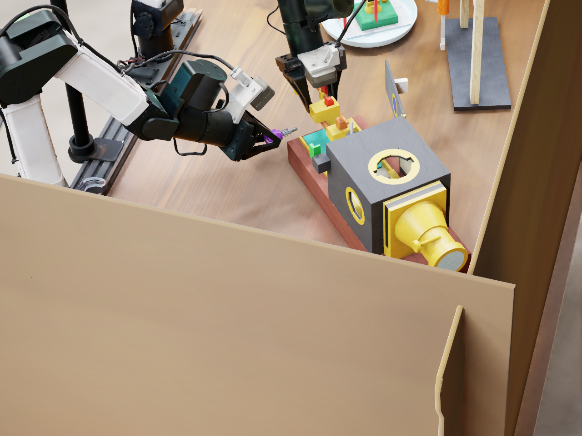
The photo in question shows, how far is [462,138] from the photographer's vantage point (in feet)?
7.70

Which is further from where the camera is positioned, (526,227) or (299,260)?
(526,227)

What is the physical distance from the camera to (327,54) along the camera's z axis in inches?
85.61

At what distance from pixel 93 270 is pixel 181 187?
3.603 feet

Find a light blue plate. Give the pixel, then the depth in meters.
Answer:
[362, 41], 2.542 meters

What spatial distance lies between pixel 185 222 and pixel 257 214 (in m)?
1.13

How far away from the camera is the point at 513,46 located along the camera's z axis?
2.51 meters

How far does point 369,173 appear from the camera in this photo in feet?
6.76

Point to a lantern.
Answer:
(383, 218)

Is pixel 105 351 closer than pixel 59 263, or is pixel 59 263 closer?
pixel 59 263

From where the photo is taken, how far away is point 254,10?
103.65 inches

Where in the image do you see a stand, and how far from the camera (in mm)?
(471,45), 2502 mm

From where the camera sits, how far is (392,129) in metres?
2.13

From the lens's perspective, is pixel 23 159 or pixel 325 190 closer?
pixel 23 159

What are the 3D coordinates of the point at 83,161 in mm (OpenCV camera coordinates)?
(-355, -97, 2336)

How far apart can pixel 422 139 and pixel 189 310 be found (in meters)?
0.96

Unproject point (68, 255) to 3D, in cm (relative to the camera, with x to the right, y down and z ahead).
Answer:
(-19.7, 3.3, 120.7)

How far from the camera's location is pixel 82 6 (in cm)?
394.4

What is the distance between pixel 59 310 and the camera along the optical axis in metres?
1.28
